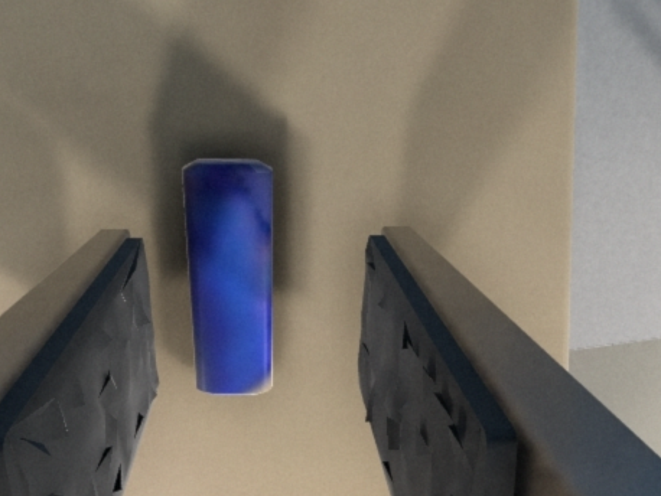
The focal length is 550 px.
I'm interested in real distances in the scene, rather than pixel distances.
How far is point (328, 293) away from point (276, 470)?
38 millimetres

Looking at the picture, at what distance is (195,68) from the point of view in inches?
3.05

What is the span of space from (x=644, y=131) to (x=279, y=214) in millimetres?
524

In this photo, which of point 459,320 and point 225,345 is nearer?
point 459,320

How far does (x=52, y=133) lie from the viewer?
78 millimetres

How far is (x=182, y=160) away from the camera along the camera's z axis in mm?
81

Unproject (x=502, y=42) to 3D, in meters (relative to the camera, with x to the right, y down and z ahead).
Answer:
(0.023, -0.028, 0.082)

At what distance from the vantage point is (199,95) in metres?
0.079

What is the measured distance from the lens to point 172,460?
9.8 cm

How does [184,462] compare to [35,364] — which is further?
[184,462]

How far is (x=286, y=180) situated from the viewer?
0.276 feet

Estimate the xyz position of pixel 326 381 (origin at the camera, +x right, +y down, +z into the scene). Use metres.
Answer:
(-0.001, 0.024, 0.096)

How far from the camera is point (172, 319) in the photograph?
8.9 centimetres

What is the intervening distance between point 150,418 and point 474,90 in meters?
0.076

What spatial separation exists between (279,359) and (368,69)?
0.048 m

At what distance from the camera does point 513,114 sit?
0.085 meters
